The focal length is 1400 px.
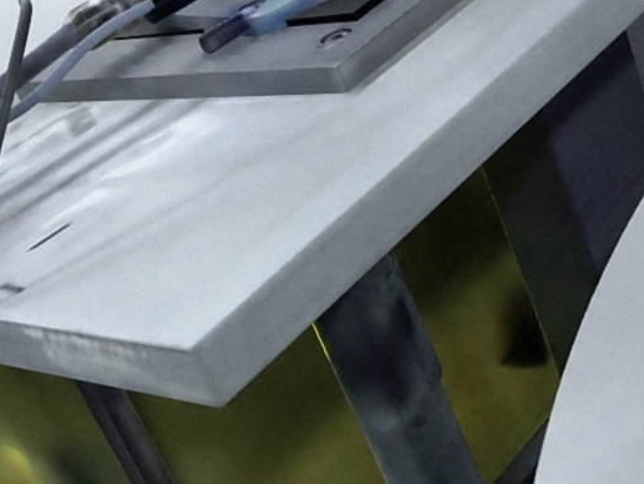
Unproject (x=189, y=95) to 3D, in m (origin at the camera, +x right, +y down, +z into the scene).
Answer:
(-0.063, -0.070, 0.676)

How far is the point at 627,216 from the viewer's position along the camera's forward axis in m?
0.708

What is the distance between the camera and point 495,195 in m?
0.706

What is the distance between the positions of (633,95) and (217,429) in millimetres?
267

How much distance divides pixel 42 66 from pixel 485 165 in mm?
227

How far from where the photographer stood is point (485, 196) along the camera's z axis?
0.825 metres

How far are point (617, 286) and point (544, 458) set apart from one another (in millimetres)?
84

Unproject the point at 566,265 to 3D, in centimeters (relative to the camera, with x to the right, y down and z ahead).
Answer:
(12.3, 1.2, 70.2)

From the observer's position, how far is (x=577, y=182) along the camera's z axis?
67.6 cm

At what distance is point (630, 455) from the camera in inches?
14.68

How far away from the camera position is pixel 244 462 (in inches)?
27.72

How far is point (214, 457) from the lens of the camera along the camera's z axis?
0.690 meters

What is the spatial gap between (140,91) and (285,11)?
87mm

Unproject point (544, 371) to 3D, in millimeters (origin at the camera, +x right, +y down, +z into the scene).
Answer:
(140, 81, 875)

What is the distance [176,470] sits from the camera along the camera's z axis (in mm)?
674

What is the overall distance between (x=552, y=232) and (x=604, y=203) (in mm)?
30

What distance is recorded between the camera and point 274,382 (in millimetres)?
715
